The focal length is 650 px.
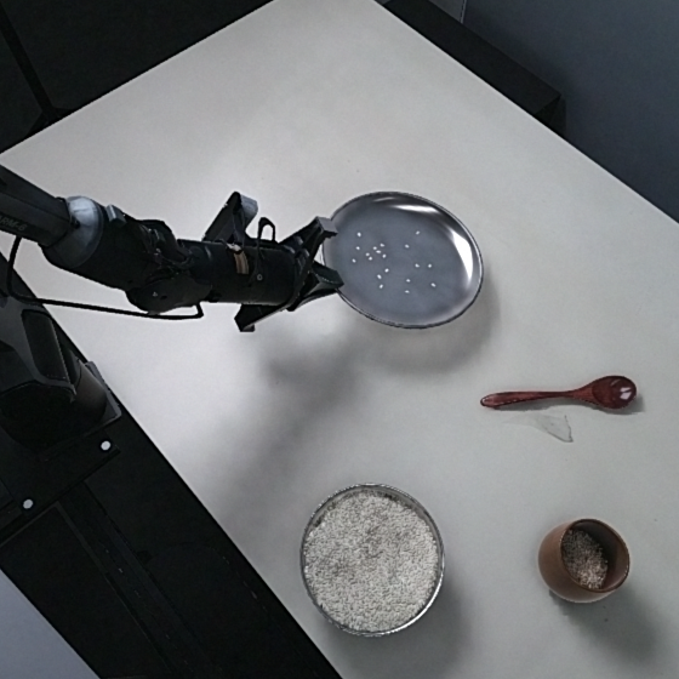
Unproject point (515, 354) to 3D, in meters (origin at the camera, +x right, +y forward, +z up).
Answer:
(0.211, 0.770, -0.018)

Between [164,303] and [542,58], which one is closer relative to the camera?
[164,303]

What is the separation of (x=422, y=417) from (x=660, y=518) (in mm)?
272

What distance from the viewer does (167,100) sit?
0.943m

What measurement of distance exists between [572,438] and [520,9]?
907 mm

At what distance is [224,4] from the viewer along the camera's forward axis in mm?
2156

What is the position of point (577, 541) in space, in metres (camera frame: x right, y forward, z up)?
(0.239, 0.646, -0.202)

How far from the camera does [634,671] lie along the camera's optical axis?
62.3 cm

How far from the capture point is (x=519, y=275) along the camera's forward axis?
0.819 metres

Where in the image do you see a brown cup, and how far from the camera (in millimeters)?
(578, 555), 638 millimeters

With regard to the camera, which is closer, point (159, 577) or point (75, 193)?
point (75, 193)

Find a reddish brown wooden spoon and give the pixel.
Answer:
[617,389]

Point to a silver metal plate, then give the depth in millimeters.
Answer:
[403, 257], 780 millimeters

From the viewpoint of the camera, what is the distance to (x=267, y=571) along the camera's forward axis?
0.659 metres

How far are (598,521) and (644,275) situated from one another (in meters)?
0.363

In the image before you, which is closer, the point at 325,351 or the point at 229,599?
the point at 325,351

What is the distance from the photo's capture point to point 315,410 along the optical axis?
736 millimetres

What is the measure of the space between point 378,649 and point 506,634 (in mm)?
126

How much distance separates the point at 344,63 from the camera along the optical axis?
0.983 m

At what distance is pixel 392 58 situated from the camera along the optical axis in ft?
3.246
